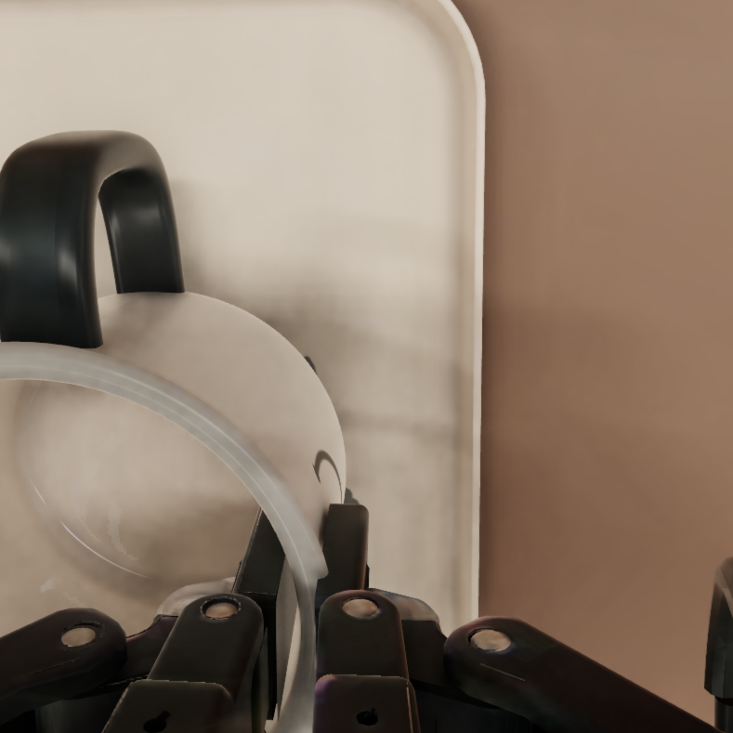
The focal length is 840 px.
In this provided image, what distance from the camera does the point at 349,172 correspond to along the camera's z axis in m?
0.221

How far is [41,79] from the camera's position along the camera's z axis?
22.1cm

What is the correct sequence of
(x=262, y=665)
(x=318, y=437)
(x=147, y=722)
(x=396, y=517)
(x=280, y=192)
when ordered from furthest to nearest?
(x=396, y=517)
(x=280, y=192)
(x=318, y=437)
(x=262, y=665)
(x=147, y=722)

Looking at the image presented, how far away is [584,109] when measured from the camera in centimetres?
21.6

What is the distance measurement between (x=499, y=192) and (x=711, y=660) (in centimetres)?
13.4

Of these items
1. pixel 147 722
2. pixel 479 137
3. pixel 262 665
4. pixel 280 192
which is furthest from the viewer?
pixel 280 192

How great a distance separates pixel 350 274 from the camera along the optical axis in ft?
0.746

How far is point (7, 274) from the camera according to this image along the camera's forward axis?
0.446 feet

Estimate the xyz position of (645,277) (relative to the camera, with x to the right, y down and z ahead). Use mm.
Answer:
(74, -24, 225)

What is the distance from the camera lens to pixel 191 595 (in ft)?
0.437

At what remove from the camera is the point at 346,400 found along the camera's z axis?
0.774 ft

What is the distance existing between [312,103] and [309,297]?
1.98 inches

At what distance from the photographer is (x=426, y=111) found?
216 mm

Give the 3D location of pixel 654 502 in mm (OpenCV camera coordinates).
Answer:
(82, 39, 240)

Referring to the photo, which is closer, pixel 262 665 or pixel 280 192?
pixel 262 665

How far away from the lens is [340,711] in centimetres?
9.2

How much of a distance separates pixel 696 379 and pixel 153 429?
0.147m

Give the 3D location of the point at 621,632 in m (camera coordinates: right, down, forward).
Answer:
(0.077, 0.080, 0.251)

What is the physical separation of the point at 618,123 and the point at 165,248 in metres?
0.118

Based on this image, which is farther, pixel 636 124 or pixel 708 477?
pixel 708 477

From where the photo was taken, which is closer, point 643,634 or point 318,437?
point 318,437

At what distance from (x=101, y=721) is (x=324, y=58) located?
164mm

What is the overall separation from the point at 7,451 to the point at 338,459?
88 millimetres
